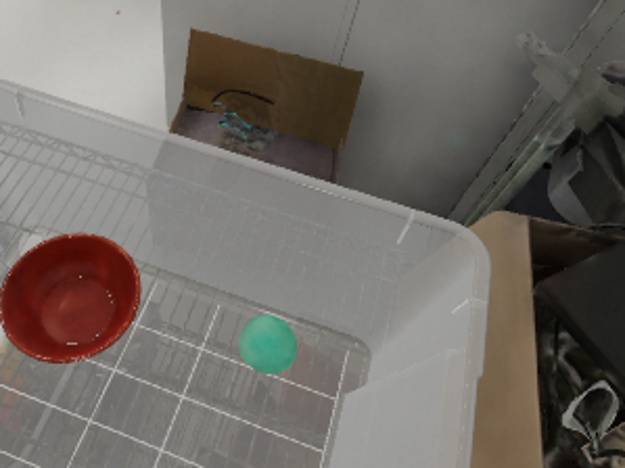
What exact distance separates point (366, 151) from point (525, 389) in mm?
1102

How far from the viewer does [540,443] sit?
49.3cm

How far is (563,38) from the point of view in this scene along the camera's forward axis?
1136 mm

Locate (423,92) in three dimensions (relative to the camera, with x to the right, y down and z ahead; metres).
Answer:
(0.247, -0.340, 1.336)

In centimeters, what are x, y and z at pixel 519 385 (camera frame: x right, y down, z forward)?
(16.8, 12.4, 51.9)

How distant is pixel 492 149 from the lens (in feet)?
4.66

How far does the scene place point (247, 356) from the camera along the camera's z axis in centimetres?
63.6

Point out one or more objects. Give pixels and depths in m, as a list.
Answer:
- red bowl (57, 287): 0.663 m
- green ball (260, 352): 0.626 m

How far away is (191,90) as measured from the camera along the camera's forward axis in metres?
1.40

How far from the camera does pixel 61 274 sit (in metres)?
0.67

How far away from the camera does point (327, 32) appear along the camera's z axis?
1.27 m

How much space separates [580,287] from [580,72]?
0.51m

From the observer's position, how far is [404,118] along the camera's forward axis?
1.42m
